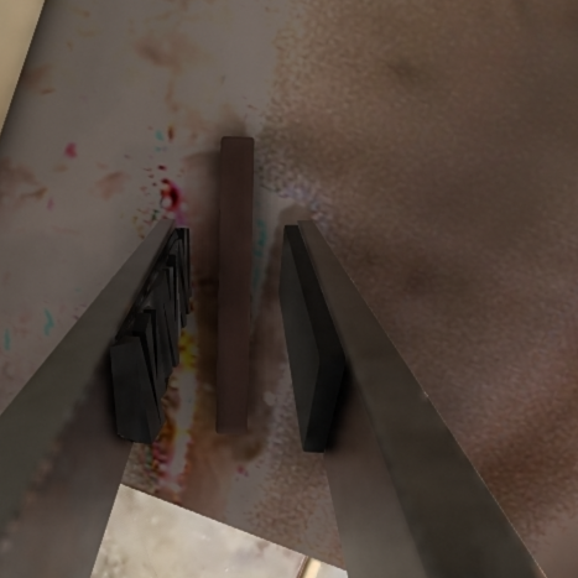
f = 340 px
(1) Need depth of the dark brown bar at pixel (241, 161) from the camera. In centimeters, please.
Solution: About 9.2 centimeters
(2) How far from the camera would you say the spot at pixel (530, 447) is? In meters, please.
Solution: About 0.118 meters
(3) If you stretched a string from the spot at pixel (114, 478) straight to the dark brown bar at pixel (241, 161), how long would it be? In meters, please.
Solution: About 0.079 meters
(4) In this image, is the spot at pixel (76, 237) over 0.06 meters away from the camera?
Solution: Yes
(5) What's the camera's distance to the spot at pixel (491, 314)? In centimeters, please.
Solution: About 11.5 centimeters
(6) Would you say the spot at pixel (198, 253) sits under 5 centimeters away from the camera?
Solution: No
